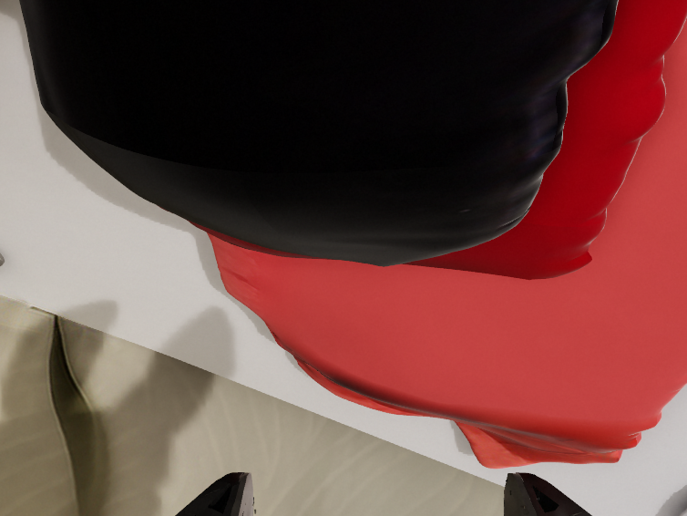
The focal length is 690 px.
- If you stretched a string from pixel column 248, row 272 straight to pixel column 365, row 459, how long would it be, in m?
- 0.182 metres
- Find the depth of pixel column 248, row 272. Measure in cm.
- 25.2 centimetres
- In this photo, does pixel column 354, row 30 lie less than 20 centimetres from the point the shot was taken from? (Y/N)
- Y
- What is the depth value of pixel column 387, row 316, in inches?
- 9.4 inches
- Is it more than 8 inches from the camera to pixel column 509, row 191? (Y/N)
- N
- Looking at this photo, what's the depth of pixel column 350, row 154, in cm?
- 13.6 centimetres
